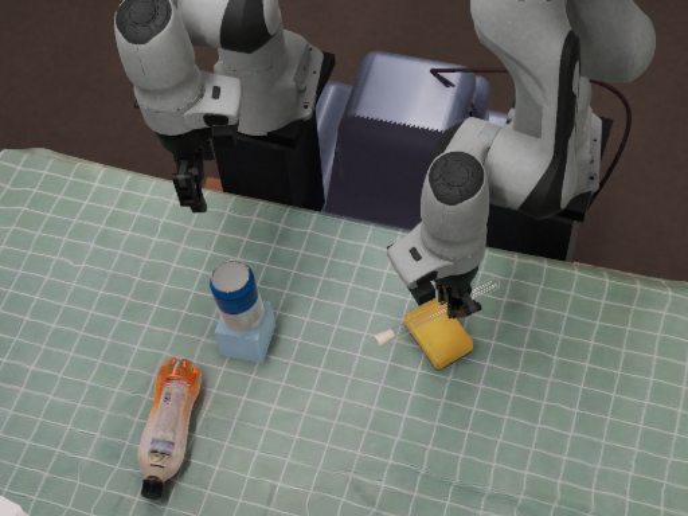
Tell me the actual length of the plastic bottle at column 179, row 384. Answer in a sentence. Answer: It's about 19 centimetres long.
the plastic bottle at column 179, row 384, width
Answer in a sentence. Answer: It measures about 6 centimetres.
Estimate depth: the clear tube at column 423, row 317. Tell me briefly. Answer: Around 175 centimetres.
